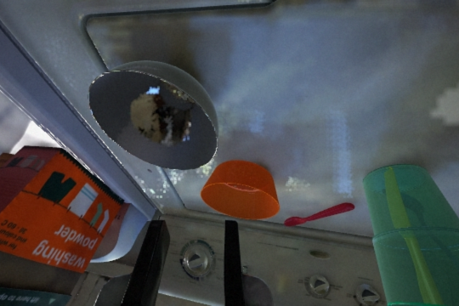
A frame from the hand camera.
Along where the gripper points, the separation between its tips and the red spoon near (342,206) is one hundred thirty-nine millimetres.
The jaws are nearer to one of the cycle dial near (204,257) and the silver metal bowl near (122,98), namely the silver metal bowl.
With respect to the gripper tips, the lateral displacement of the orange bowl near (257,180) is sixty millimetres right.
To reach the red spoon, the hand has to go right.
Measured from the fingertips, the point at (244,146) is one hundred seventy-one millimetres away.
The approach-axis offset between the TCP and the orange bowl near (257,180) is one hundred twenty-one millimetres.
